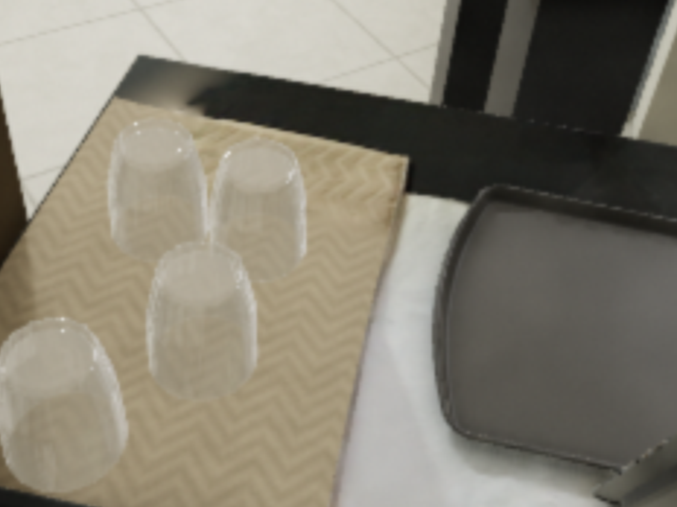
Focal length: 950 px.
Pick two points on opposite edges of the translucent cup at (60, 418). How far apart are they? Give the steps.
Real span ≈ 11.2 cm
Opposite edges: (36, 321), (78, 489)
Apparent span = √((78 - 36)² + (489 - 321)²) = 173 px
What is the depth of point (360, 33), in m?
2.350
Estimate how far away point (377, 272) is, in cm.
75.6
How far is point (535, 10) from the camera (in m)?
0.961
